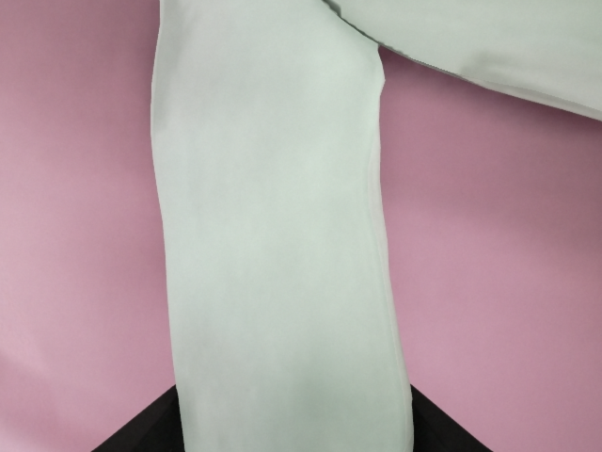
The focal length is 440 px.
Work out which of point (388, 366) and point (89, 222) is closer to the camera. That's point (388, 366).
Can you estimate how far point (412, 443) is from point (388, 366)? Roughly 1.8 centimeters in a straight line.
Say which is nearer to the lens: point (412, 443) or point (65, 351). The closer one is point (412, 443).
How far into the scene is point (540, 60), counting from the camera? Close to 8.4 centimeters.
